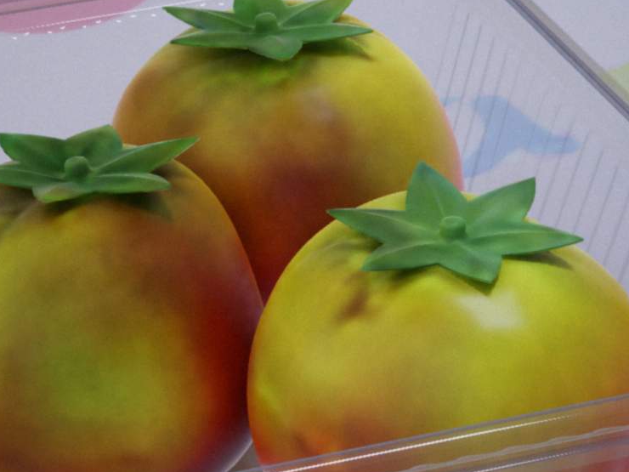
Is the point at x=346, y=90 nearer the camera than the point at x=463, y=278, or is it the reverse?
The point at x=463, y=278
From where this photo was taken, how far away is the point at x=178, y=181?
549 millimeters
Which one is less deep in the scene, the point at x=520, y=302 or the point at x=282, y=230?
The point at x=520, y=302
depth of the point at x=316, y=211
575 millimeters
